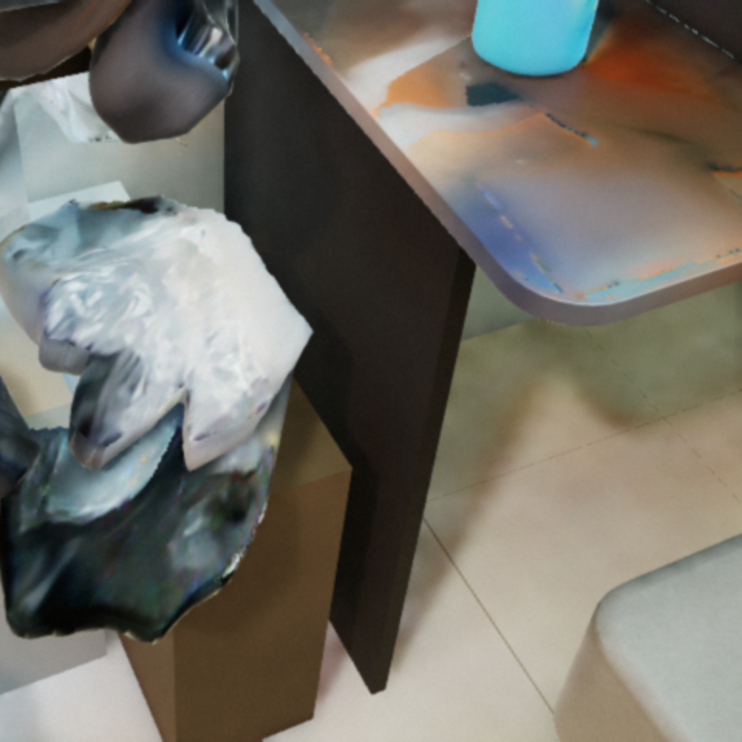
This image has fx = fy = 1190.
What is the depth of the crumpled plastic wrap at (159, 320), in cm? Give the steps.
True span ≈ 18.6 cm
Edge pixels: (57, 372), (265, 268)
Span in pixels = √((265 - 57)² + (372 - 268)²) = 233 px
Distance from the camera = focal length × true span / span in pixels = 1190 × 18.6 / 233 = 95.0 cm
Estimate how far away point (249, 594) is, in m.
1.052
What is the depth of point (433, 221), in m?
0.866
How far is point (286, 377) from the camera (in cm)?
91.0
